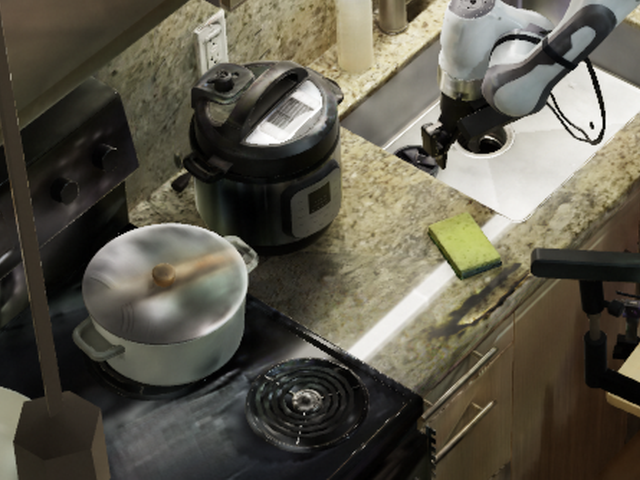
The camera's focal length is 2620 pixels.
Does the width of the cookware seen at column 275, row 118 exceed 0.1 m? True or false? true
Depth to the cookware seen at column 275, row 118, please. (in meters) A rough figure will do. 4.1 m
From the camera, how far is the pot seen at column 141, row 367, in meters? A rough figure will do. 3.9 m
